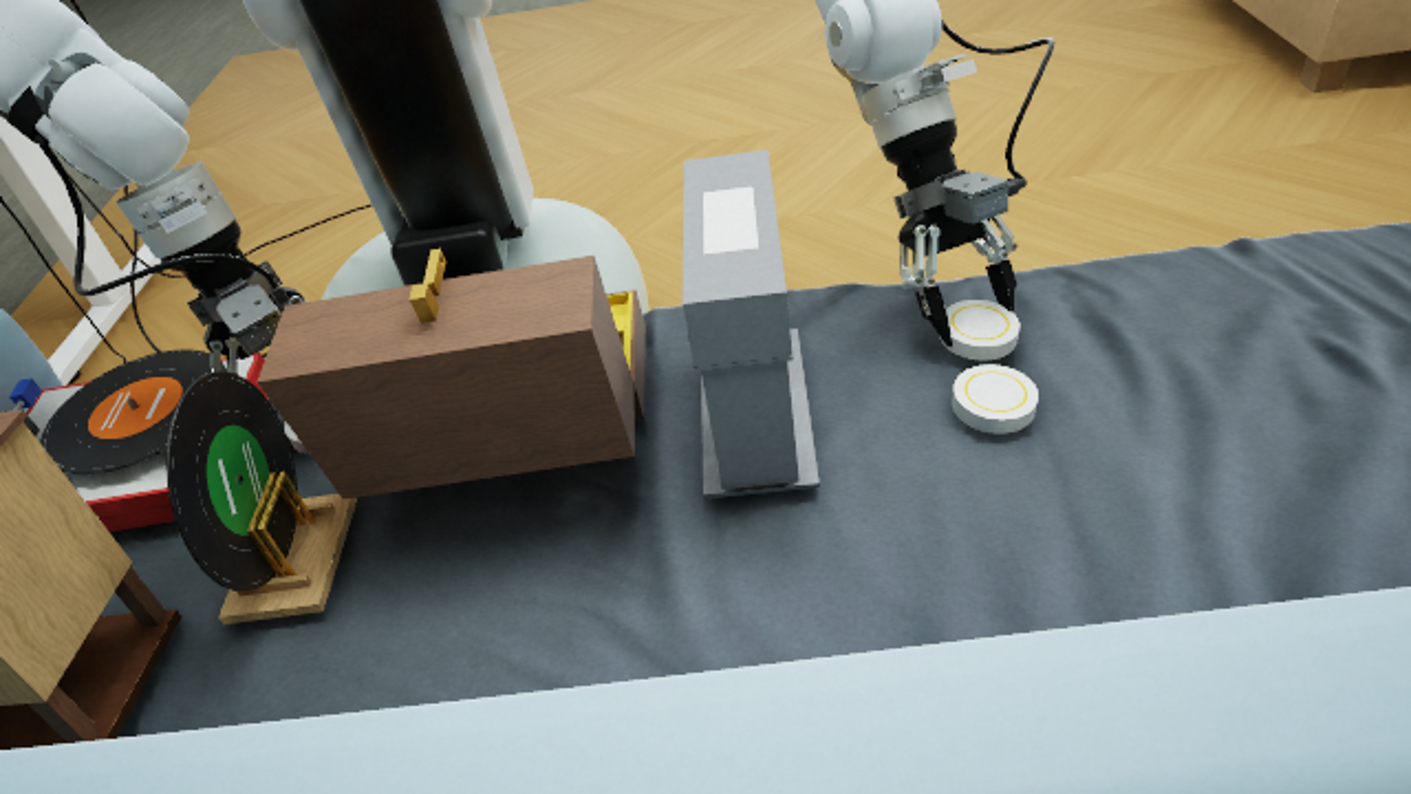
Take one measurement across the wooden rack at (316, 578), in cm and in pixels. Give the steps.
Real span ≈ 6.2 cm
Opposite edges: (260, 550), (334, 574)
Apparent span = sqrt((334 - 260)^2 + (574 - 550)^2) = 78 px
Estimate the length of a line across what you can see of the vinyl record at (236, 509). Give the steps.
Real span ≈ 17.3 cm
Opposite edges: (213, 372), (250, 590)
Apparent span = sqrt((250 - 213)^2 + (590 - 372)^2) = 221 px
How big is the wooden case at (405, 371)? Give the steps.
Real span ≈ 33.4 cm
Opposite edges: (264, 392), (645, 336)
Apparent span = sqrt((645 - 264)^2 + (392 - 336)^2) = 385 px
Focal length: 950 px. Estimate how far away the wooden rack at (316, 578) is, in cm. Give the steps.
Distance from the camera = focal length * real span / apparent span = 950 * 6.2 / 78 = 75.5 cm
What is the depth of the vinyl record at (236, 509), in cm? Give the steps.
Distance from the camera = focal length * real span / apparent span = 950 * 17.3 / 221 = 74.4 cm
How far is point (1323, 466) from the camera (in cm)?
75.6
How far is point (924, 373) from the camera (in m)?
0.889
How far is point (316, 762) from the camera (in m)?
0.321
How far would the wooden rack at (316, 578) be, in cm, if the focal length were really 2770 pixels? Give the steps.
Distance from the camera = focal length * real span / apparent span = 2770 * 6.2 / 78 = 220.2 cm
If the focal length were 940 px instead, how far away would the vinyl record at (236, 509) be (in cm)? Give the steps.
Distance from the camera = focal length * real span / apparent span = 940 * 17.3 / 221 = 73.6 cm
